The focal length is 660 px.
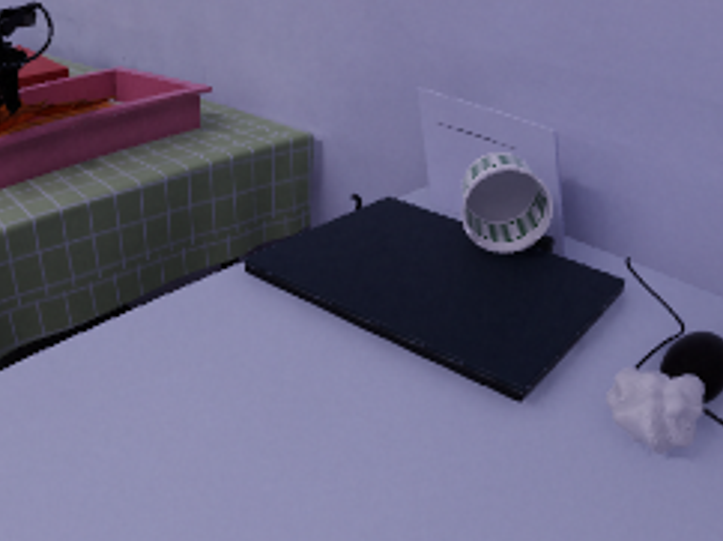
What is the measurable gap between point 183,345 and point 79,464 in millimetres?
152

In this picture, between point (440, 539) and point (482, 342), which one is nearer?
point (440, 539)

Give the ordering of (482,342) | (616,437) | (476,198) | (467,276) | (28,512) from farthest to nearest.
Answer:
(476,198), (467,276), (482,342), (616,437), (28,512)

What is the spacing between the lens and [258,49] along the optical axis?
1.069 metres

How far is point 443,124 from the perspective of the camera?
2.542 ft

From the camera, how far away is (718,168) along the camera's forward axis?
62.3 centimetres

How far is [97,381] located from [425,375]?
261mm

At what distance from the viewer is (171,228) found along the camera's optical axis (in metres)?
0.879

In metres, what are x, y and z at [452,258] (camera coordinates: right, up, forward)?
(0.091, 0.012, 0.663)

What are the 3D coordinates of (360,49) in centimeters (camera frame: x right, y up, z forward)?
(-0.5, 31.6, 91.7)

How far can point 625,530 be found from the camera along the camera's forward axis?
14.76 inches

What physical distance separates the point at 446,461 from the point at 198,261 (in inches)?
23.52

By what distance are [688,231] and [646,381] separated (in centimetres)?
30.8

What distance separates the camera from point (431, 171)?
81.3 cm

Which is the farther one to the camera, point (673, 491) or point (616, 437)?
point (616, 437)

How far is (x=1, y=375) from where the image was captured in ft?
1.601

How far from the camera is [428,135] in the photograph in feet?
2.622
